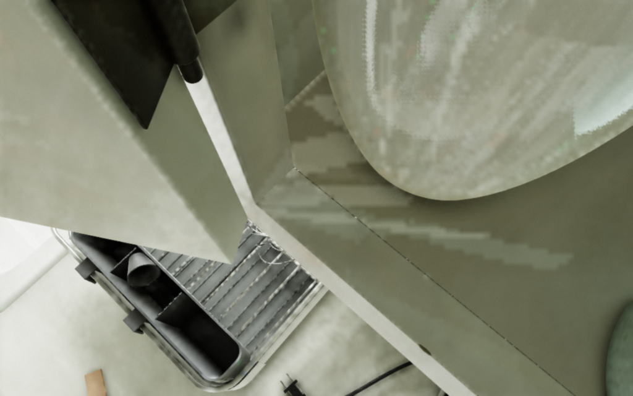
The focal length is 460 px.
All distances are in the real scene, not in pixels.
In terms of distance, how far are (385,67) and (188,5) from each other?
38 millimetres

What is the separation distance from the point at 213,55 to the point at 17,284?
713 mm

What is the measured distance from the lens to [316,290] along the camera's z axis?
538 millimetres

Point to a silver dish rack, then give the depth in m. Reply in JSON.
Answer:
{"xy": [279, 336], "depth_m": 0.524}

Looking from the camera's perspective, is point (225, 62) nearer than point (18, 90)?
No

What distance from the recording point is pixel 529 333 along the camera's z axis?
0.489 feet

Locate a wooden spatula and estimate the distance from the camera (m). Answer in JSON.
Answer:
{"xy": [96, 385], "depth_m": 0.615}

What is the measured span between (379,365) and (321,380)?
0.266 feet

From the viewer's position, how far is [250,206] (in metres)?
0.179

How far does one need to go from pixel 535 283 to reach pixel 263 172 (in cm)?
9.9

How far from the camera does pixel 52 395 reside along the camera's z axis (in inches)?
24.24

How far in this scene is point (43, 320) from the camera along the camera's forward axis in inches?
25.69

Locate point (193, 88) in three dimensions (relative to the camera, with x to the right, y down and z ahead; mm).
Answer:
(-30, -27, 113)

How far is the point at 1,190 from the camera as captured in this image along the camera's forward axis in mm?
130

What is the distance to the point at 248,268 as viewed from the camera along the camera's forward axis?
26.39 inches

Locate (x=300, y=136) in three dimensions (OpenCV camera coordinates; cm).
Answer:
(-0.6, -2.4, 17.8)

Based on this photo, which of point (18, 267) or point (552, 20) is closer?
point (552, 20)

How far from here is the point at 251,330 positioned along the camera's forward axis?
0.637 metres

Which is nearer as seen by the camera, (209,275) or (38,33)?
(38,33)
